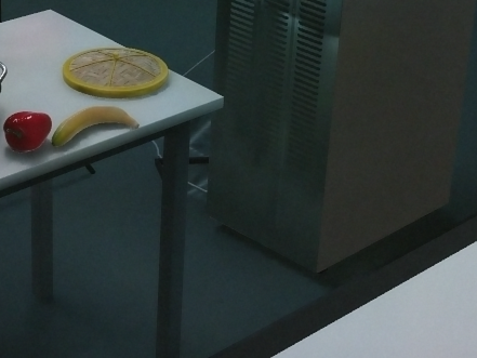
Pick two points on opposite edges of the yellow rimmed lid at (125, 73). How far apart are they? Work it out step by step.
True size ~ 22.0 cm
Edge pixels: (62, 73), (168, 73)
Apparent size = 168 - 62 = 106 px
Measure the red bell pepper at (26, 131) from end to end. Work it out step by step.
True size ~ 8.5 cm
Edge pixels: (4, 131), (50, 131)
Apparent size = 50 - 4 = 46 px
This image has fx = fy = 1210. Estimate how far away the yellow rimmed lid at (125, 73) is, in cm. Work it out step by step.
Distance from the camera = focal length * true size / apparent size = 1210 * 22.0 / 106 = 251.1 cm
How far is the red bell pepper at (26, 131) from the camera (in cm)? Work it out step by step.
Distance from the camera = focal length * true size / apparent size = 1210 * 8.5 / 46 = 223.6 cm
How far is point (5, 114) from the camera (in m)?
2.359
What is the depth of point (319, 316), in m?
2.967
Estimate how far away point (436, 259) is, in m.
3.264
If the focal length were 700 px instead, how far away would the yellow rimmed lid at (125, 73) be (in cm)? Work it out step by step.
Distance from the camera = focal length * true size / apparent size = 700 * 22.0 / 106 = 145.3 cm
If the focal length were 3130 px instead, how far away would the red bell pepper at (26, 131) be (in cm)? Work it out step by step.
Distance from the camera = focal length * true size / apparent size = 3130 * 8.5 / 46 = 578.4 cm
